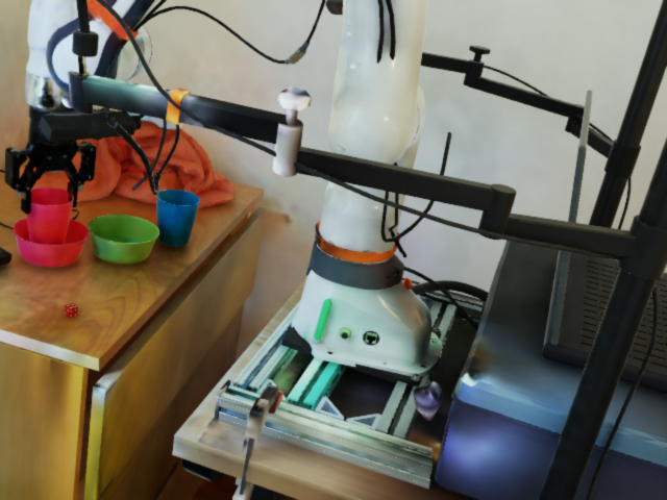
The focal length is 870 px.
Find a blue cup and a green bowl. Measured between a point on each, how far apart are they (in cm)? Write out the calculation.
Blue cup: pixel (178, 220), depth ≈ 149.9 cm
Green bowl: pixel (126, 241), depth ≈ 151.4 cm
Offset in the image plane ≈ 9.9 cm
Depth offset = 151.4 - 149.9 = 1.5 cm
Total distance = √(offset in the image plane² + depth offset²) = √(9.9² + 1.5²) = 10.0 cm
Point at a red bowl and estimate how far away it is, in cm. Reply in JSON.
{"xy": [22, 235], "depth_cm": 142.8}
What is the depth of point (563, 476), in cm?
93.0
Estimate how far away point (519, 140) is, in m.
1.755
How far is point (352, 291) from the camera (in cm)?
122.0
